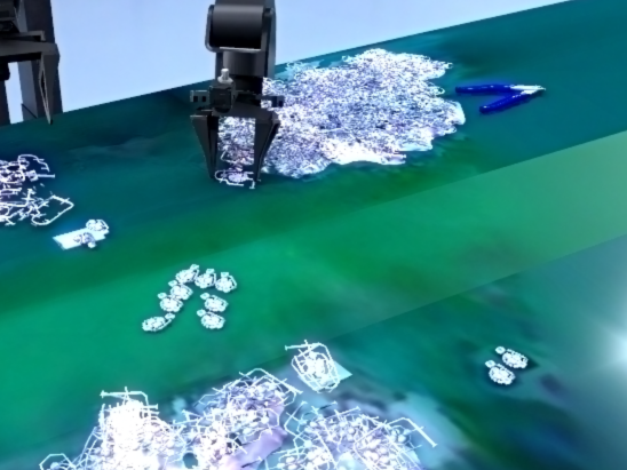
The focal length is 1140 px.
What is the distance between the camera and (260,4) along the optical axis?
1308 millimetres

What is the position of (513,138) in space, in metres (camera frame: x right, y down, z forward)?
(0.256, -0.123, 1.471)

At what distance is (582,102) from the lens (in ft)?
5.17

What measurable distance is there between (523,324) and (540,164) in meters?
0.36

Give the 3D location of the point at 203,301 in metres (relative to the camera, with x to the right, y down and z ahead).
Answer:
(-0.110, 0.066, 1.131)

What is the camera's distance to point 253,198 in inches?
51.98

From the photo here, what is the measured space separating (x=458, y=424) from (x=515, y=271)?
10.46 inches

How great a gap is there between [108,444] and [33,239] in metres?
0.38

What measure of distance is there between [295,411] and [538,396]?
0.22 m

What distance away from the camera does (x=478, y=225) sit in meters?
1.27

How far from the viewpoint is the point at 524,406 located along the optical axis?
39.15 inches

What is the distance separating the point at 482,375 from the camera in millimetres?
1032

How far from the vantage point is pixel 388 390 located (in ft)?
3.32

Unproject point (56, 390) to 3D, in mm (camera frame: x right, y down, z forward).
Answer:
(-228, 138, 1003)

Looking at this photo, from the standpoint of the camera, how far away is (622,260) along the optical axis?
121.3cm

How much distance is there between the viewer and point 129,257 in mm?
1201
